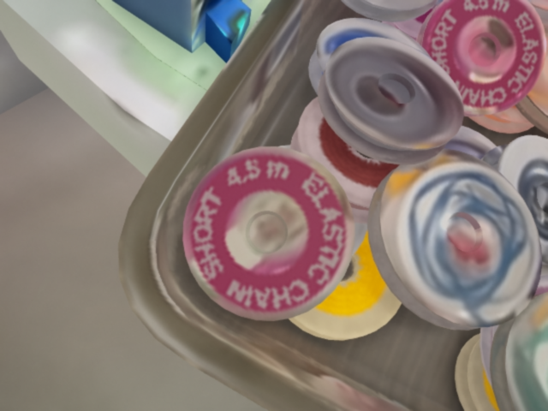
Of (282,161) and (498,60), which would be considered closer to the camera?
(282,161)

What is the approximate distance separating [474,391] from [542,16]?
176 mm

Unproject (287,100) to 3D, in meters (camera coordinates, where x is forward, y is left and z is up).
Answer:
(0.205, -0.006, 0.047)

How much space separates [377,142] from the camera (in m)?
0.154

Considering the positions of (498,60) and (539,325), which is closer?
(539,325)

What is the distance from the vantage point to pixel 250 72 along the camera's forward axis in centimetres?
17.5

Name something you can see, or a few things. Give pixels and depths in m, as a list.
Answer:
- pale green liner [188,66]: 0.206 m
- elastic spool [425,250]: 0.147 m

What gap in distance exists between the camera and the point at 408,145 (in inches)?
5.79

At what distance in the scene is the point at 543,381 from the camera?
14.3cm

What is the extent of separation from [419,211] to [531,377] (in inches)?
2.40

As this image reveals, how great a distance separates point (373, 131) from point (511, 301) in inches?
2.79

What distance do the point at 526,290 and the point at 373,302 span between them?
51 mm

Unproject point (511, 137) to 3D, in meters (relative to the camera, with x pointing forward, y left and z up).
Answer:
(0.220, -0.113, 0.032)

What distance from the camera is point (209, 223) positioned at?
15.3cm

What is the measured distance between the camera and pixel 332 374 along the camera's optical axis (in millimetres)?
160

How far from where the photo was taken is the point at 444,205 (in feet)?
0.509

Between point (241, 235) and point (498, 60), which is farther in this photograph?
point (498, 60)

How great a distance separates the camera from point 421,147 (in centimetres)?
14.8
